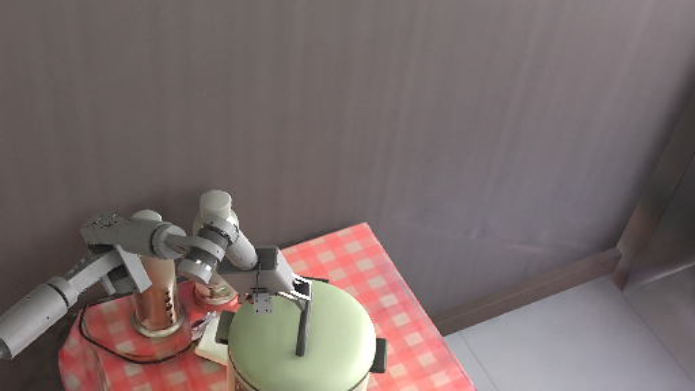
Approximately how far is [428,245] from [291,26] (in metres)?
1.003

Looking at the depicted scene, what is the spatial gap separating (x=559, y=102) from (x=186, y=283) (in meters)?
1.053

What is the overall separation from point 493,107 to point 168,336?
94.9cm

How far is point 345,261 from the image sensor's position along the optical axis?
2.344m

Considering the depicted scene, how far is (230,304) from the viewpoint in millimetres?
2213

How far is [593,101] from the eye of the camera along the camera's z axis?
2.573 meters

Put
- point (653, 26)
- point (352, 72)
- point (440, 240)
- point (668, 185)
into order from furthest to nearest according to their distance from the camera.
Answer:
point (668, 185) > point (440, 240) > point (653, 26) > point (352, 72)

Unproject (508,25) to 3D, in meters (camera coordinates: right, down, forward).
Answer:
(0.362, -0.384, 2.185)

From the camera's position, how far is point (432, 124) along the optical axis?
231.7 centimetres

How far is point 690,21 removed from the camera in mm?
2513

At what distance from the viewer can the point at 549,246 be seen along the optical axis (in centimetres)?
305.2

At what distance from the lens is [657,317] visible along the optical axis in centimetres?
326.1

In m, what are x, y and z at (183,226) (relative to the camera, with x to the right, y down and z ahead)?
(-0.364, 0.068, 2.160)

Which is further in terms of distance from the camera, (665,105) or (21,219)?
(665,105)

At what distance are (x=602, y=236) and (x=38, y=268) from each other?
1870mm

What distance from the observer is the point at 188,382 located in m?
2.080

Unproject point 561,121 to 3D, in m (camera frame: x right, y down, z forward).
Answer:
(0.566, -0.196, 2.570)

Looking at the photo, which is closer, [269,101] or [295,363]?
[295,363]

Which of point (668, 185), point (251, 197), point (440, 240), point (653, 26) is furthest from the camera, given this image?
point (668, 185)

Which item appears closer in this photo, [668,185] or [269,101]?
[269,101]

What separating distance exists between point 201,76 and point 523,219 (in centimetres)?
130.1

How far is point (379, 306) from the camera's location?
7.425 ft

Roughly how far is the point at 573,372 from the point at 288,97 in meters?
1.554
